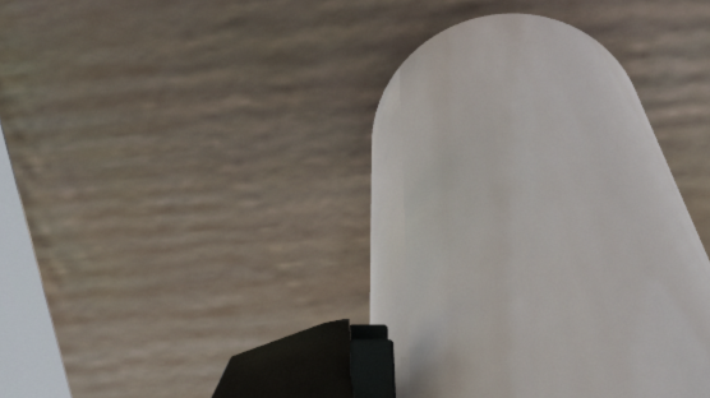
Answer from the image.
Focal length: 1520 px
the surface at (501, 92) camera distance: 5.5 inches
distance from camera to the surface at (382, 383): 3.7 inches
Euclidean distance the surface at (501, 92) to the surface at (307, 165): 2.4 inches
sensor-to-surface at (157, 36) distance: 7.4 inches
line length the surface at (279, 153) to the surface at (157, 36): 0.8 inches
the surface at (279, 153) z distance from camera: 7.7 inches
